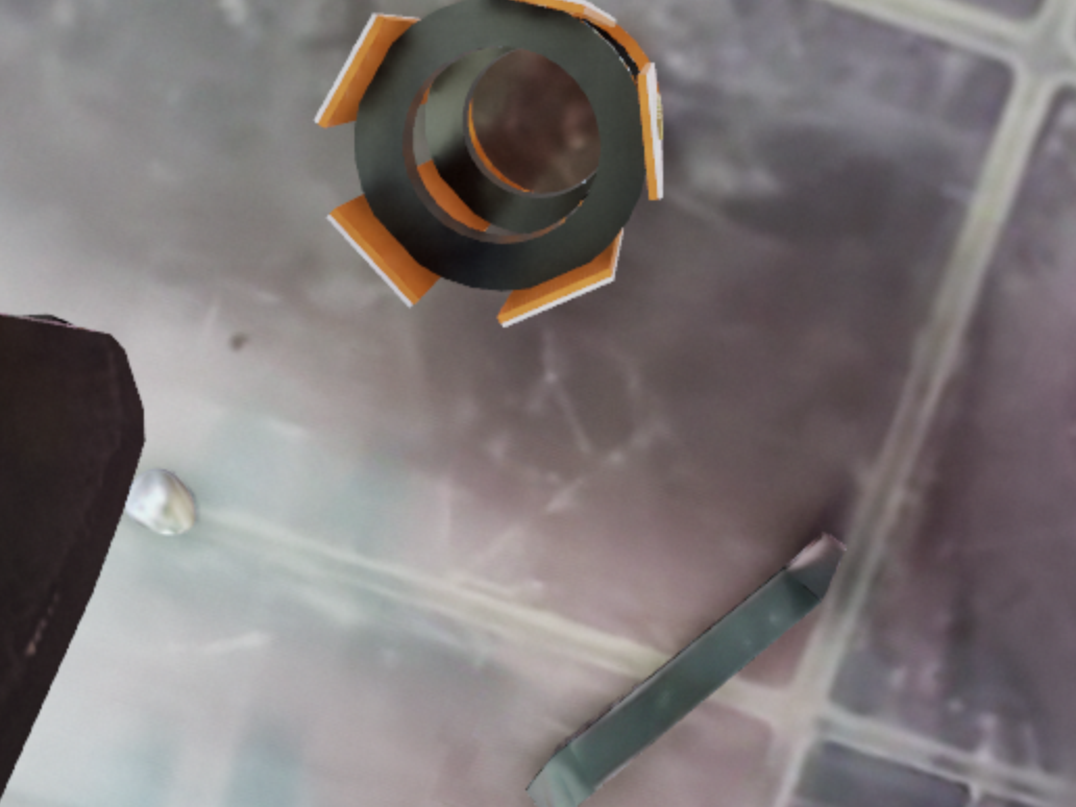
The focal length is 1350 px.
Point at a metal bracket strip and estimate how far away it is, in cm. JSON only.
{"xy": [622, 747], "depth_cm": 27.3}
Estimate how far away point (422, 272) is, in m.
0.164
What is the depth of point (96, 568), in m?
0.097
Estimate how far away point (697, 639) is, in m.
0.272
